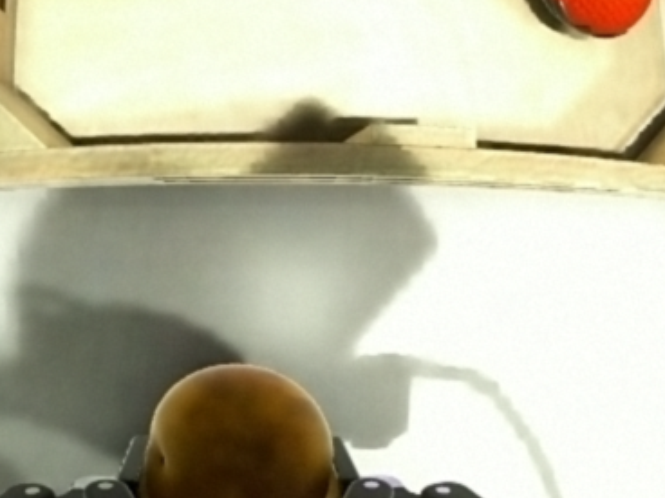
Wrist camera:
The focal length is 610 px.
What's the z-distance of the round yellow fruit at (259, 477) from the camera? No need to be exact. Approx. 0.15 m
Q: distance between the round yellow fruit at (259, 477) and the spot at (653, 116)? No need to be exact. Approx. 0.21 m
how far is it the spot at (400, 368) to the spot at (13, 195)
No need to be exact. Approx. 0.16 m
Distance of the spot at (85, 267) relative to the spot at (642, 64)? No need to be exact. Approx. 0.23 m
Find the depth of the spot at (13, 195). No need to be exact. Approx. 0.20 m
